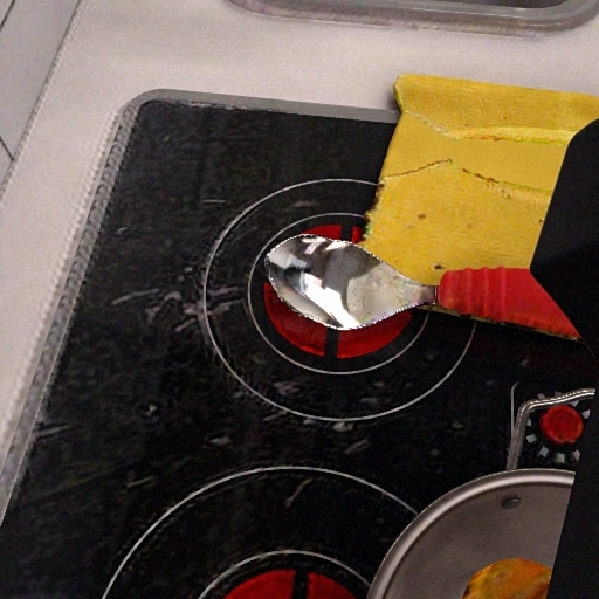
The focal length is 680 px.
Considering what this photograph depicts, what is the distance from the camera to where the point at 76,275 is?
22.9 cm

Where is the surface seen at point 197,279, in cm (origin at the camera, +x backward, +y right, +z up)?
(-22.9, -3.4, 0.7)

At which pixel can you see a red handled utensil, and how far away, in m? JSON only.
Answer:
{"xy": [321, 294], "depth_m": 0.218}

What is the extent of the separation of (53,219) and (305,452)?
0.411 ft

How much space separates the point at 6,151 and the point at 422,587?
20.6cm

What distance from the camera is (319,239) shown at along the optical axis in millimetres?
223

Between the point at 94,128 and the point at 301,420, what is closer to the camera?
the point at 301,420

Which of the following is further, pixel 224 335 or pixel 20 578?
pixel 224 335

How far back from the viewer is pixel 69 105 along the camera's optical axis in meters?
0.271

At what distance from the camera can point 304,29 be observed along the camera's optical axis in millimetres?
290

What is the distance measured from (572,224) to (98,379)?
17.7 cm

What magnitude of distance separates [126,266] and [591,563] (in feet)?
0.683

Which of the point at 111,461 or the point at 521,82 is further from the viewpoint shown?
the point at 521,82

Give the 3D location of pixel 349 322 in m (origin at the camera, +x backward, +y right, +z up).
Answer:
(-0.215, 0.016, -0.007)

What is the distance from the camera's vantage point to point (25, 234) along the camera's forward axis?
24.2 cm

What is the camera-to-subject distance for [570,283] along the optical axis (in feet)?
0.204

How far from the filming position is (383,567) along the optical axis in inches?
6.28

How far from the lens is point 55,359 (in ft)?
0.706
